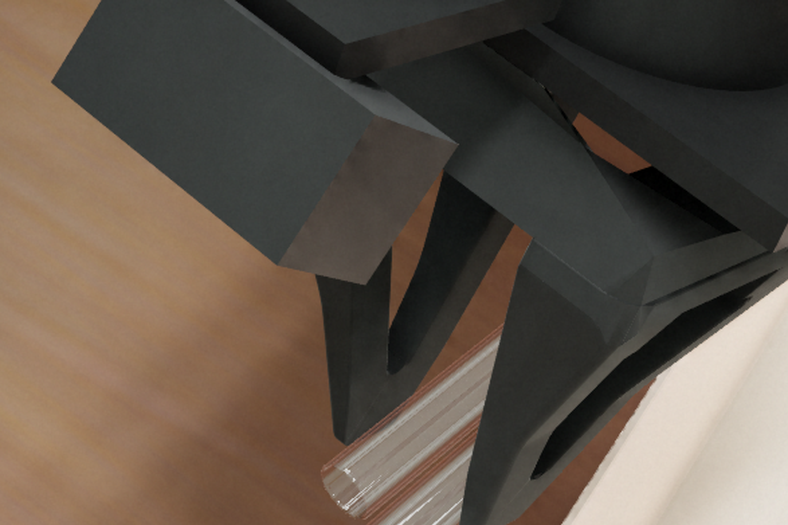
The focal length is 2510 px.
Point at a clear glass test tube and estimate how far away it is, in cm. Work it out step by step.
Position in the image: (434, 430)
Edge pixels: (408, 398), (449, 449)
Apparent size = sqrt((449 - 408)^2 + (449 - 398)^2) = 65 px
True size ≈ 1.2 cm
Depth = focal length * true size / apparent size = 2510 * 1.2 / 65 = 46.3 cm
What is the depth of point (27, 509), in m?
0.54
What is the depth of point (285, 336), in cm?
55.8
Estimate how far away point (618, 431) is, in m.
0.54
